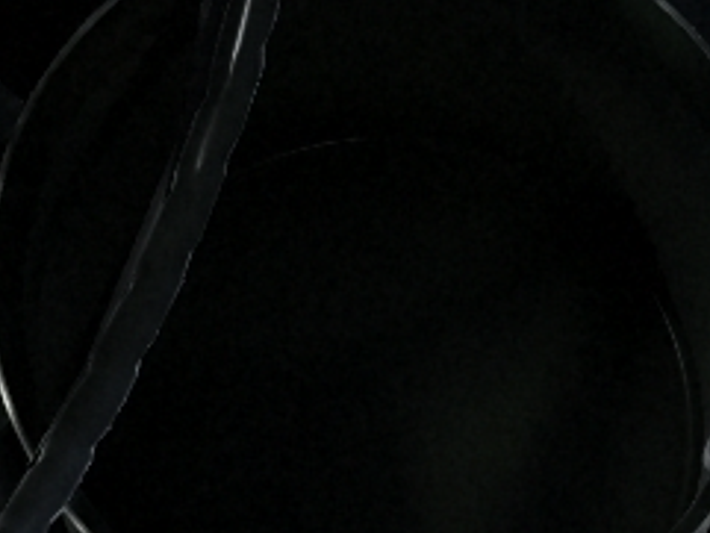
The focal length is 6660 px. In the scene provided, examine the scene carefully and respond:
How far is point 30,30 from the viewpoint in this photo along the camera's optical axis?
5.720 ft

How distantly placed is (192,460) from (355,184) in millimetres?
84

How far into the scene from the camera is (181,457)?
167.4 cm

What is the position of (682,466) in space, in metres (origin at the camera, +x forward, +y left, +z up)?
(1.674, -0.082, -0.050)

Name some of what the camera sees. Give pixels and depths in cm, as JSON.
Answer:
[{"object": "dark pot", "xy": [455, 369], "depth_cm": 168.1}]

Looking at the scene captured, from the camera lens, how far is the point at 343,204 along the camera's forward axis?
1.70 meters

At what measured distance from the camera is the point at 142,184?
5.453 ft

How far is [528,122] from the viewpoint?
5.490 ft

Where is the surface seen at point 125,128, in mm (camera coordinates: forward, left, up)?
(1622, 56, 34)

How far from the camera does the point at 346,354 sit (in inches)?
66.24

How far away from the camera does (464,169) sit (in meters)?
1.70

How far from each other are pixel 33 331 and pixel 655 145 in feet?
0.53

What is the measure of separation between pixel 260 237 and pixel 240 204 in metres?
0.01

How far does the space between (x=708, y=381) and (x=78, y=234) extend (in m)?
0.16

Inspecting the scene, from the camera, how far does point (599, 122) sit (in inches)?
64.79
